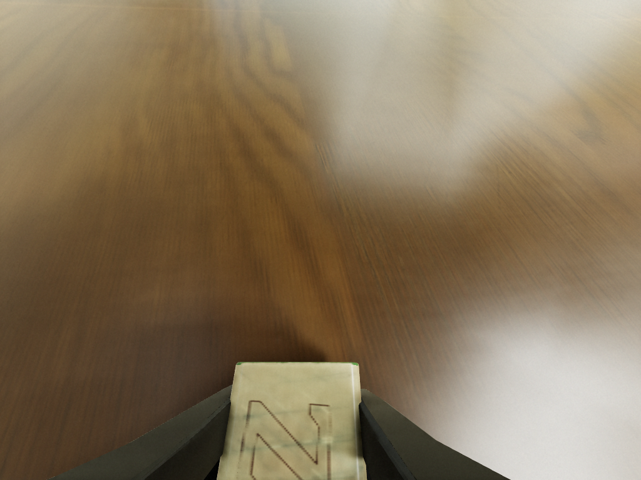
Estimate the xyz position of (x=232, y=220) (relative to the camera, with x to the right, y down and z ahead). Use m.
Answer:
(-0.047, -0.010, 0.123)

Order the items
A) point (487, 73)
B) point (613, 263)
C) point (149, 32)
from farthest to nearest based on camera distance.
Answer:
point (149, 32), point (487, 73), point (613, 263)

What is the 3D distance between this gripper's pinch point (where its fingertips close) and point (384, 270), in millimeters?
65

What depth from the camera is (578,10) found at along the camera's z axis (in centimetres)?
27.5

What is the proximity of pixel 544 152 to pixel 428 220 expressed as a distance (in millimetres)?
103

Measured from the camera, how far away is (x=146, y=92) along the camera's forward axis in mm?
183

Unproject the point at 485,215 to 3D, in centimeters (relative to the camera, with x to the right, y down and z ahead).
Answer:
(8.9, -1.3, 12.6)

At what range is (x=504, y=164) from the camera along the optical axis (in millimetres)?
145

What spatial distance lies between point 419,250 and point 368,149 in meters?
0.076

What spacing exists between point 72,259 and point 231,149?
0.327 feet

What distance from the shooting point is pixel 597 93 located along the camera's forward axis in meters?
0.186

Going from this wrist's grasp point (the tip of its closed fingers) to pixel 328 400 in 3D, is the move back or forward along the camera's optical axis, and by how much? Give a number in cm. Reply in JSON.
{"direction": "back", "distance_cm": 1.6}

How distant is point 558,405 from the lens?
0.084 meters

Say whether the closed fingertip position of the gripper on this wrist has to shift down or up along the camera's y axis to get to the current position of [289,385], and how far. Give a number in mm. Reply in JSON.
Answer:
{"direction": "up", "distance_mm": 16}

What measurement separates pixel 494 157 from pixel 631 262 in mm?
83

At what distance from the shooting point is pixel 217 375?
8.8 centimetres

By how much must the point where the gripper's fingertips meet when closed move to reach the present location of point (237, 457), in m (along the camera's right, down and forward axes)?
(-0.011, -0.006, -0.021)

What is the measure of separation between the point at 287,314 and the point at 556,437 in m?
0.103

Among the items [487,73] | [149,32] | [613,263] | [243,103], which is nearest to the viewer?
[613,263]

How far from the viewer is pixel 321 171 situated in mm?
141

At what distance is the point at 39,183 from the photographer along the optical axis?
0.443 ft

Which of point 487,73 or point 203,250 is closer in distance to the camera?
point 203,250

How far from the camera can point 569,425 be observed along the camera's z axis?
0.265ft

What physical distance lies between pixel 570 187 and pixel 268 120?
194 millimetres

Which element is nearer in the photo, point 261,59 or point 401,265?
point 401,265

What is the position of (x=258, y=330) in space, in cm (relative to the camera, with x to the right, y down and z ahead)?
(-2.6, 3.7, 9.6)
